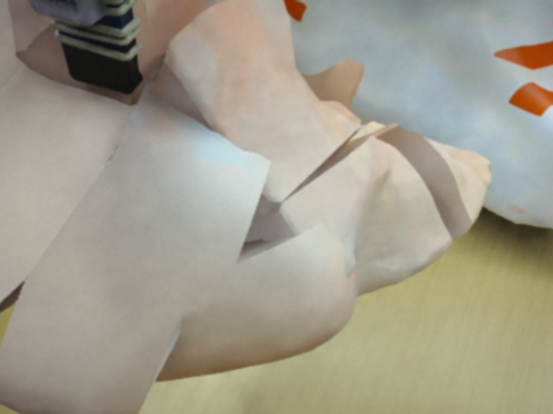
Compute the depth of point (277, 159) in camera coordinates. I need it in centimeters. Round it.
Answer: It's 23 cm away.
distance camera point (477, 45)
I need it in centimeters. Round it.
Answer: The depth is 49 cm.
In three-dimensional space, how far apart are point (108, 356) and point (135, 221)? I need it in centimeters. Round it.
Answer: The distance is about 4 cm.
how far away is point (108, 356) from the camera in this shot
I need it in centimeters. Round it.
Answer: It's 22 cm away.
distance from camera to point (294, 263)? I need it in centimeters. Round it.
Answer: The camera is 22 cm from point (294, 263).
Estimate the distance from the camera to point (135, 221). I need it in centimeters. Round it.
Answer: Somewhere near 21 cm.
Can you tell how far point (299, 221) is from the camera? I need it in centimeters. Round it.
Answer: Maybe 23 cm.
Report the depth value at point (219, 31). I need it in centimeters. Round it.
Answer: Maybe 23 cm.
